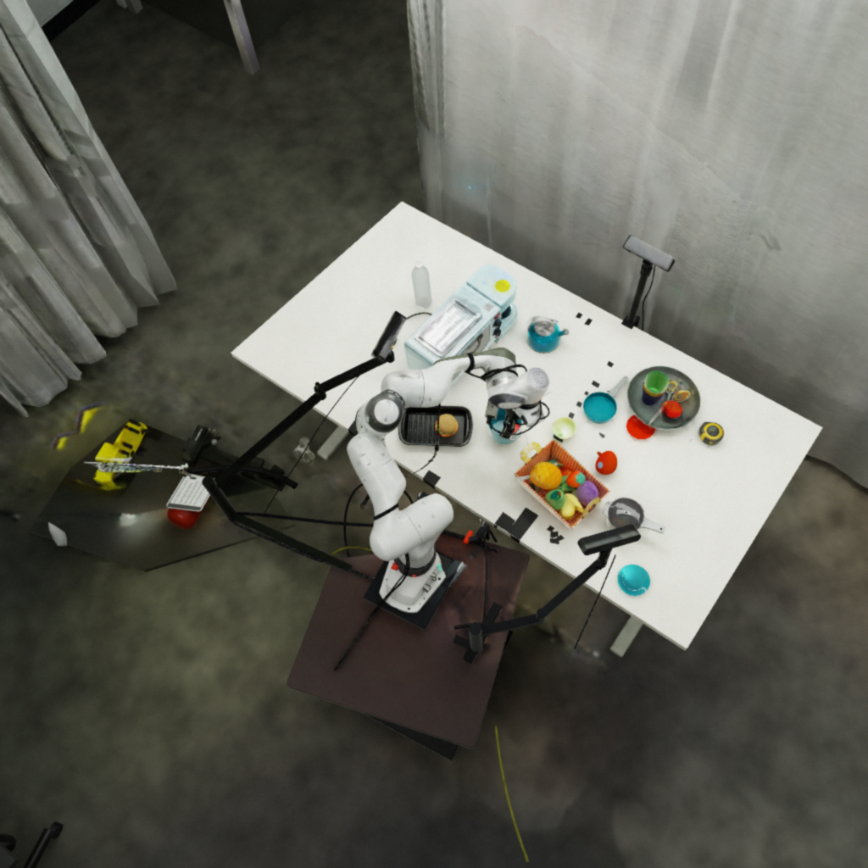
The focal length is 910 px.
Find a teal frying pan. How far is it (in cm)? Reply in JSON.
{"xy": [601, 402], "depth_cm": 314.8}
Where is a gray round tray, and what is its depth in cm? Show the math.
Pixel: (635, 383)
Opposite edges: (627, 398), (699, 398)
Size in the image = 699 - 627 = 72 px
True size ≈ 24.4 cm
Depth = focal length × true size / size in the image = 910 × 24.4 / 72 = 308.4 cm
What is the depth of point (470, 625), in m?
2.55
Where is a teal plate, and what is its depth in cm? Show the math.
Pixel: (629, 575)
Opposite edges: (617, 580), (650, 580)
Size in the image = 650 - 617 = 33 px
True size ≈ 10.3 cm
Depth = focal length × true size / size in the image = 910 × 10.3 / 33 = 284.0 cm
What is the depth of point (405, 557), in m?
2.61
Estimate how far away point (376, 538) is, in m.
2.51
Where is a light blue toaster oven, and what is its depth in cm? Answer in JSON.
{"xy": [497, 302], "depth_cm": 310.9}
